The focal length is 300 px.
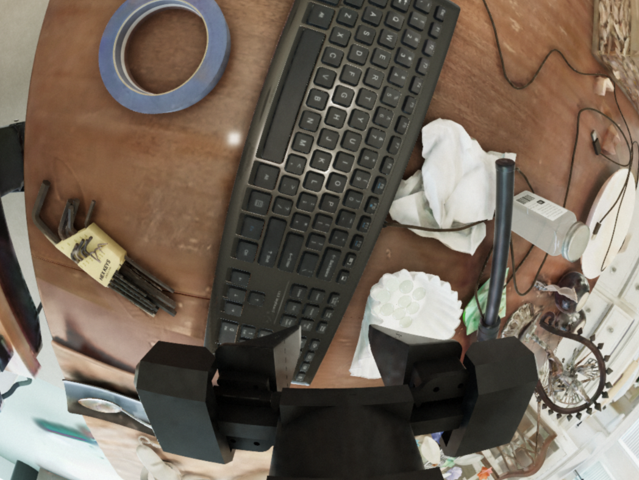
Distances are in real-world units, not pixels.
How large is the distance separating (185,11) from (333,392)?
28.2 centimetres

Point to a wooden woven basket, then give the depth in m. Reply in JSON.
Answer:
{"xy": [616, 58], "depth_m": 0.217}

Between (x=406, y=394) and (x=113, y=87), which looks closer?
(x=406, y=394)

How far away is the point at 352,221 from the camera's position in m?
0.265

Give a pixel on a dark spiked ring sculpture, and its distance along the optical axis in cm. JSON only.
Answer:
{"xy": [515, 323], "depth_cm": 41.7}

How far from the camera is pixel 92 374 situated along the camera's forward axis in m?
0.315

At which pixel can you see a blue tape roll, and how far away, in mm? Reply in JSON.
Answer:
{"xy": [125, 85], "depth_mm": 174}

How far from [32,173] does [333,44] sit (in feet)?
1.059

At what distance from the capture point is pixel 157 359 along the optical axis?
11.0 centimetres

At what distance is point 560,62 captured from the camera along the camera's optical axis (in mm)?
249

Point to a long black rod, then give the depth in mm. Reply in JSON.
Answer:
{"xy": [506, 178], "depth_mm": 235}

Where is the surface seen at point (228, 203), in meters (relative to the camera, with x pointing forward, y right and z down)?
(0.261, -0.083, -0.032)

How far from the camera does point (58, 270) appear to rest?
25.1 centimetres

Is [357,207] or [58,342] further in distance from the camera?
[58,342]

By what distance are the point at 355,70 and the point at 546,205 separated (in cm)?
26.1

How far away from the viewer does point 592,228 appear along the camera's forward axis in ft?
1.251

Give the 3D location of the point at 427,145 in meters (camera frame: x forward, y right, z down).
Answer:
(0.253, 0.099, -0.087)

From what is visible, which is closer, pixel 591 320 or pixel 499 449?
pixel 591 320

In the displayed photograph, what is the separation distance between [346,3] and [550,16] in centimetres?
28.9

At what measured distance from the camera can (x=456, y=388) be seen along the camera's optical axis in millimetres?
113

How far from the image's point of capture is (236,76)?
215 mm

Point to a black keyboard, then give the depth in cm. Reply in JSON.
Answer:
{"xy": [381, 49], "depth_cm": 20.5}
